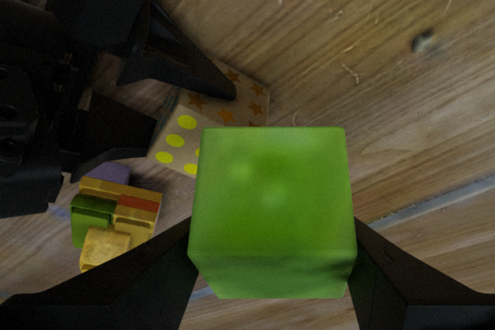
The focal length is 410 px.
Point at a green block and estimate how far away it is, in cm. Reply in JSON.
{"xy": [294, 195], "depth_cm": 13.8}
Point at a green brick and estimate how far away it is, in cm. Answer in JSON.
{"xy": [100, 214], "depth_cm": 31.8}
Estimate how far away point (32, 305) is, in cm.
9.4
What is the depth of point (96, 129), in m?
0.255
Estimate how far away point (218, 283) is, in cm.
15.3
